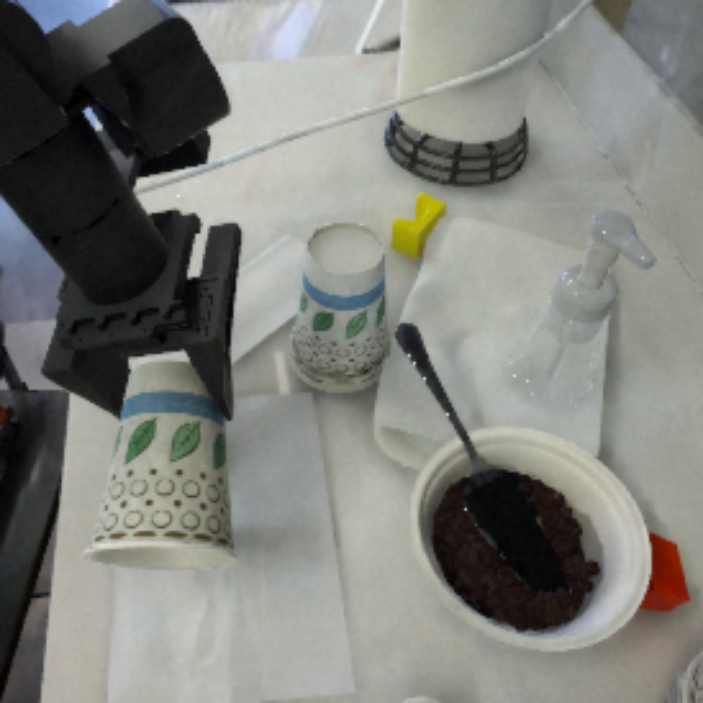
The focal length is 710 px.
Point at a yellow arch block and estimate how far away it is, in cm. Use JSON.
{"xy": [424, 221], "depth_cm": 70.3}
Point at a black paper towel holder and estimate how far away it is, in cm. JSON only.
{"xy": [411, 155], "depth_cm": 79.2}
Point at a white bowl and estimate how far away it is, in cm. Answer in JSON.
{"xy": [516, 447], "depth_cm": 51.5}
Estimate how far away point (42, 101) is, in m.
0.30
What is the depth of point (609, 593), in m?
0.46
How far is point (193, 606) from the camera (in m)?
0.48
